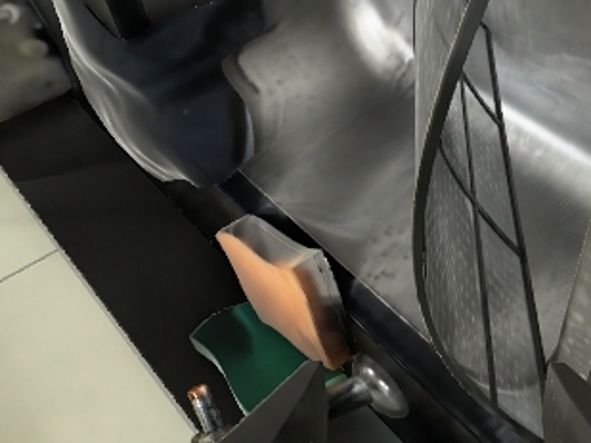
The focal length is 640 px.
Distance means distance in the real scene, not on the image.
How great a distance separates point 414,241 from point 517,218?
188mm

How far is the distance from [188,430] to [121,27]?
283 millimetres

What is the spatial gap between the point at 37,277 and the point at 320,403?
0.553m

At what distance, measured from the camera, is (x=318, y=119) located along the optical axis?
0.496 m

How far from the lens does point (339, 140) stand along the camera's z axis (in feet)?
1.570

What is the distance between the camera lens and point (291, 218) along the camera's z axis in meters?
0.439

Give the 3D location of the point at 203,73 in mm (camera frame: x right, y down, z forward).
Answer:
(-60, -102, 472)

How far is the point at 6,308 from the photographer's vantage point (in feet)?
1.961

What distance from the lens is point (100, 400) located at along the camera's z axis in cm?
51.8

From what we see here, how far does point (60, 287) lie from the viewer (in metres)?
0.604

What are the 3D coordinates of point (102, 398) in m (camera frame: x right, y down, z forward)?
(-0.143, 0.137, 0.519)

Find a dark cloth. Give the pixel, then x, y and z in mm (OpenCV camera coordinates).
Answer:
(163, 121), at (-87, -69, 474)

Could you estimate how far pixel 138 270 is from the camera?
573 mm

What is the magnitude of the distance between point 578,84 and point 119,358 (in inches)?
15.89

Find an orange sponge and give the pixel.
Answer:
[316, 317]

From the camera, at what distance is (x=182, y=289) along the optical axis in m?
0.550
